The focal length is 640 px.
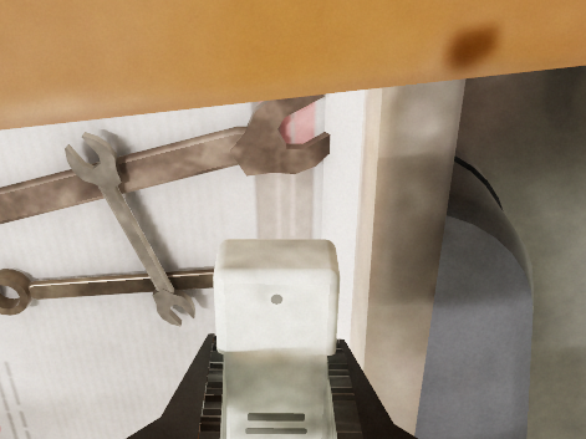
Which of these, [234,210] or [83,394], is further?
[83,394]

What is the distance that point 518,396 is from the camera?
78.2 cm

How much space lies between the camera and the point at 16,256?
0.271 metres

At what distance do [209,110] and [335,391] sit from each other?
6.14 inches

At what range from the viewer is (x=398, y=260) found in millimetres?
196

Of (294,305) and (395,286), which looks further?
(395,286)

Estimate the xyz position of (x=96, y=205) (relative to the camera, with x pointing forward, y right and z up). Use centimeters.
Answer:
(25.9, -8.0, 0.6)

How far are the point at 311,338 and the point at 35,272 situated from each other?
19.7cm

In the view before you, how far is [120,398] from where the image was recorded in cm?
31.2

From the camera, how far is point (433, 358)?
73.5 cm

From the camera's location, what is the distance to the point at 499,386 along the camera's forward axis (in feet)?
2.502

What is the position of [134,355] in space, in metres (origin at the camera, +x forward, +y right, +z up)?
(0.298, -0.074, -0.063)

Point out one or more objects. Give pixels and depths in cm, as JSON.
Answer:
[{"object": "thin ring spanner", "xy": [79, 282], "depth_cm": 27.1}, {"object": "small spanner", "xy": [164, 300], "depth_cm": 27.2}, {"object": "large brown spanner", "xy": [198, 154], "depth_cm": 24.3}]

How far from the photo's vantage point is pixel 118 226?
0.264 m

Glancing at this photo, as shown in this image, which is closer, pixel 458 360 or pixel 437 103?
pixel 437 103

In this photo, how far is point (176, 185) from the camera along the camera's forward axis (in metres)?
0.255

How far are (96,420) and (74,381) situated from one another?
0.090 ft
